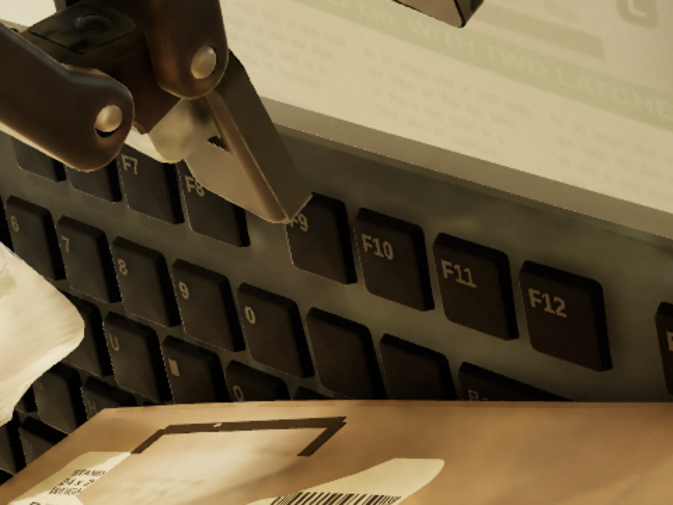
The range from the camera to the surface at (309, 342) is 0.472m.
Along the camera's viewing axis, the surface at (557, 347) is 0.417m out.
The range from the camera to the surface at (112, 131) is 0.388m.
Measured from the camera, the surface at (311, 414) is 0.464m away.
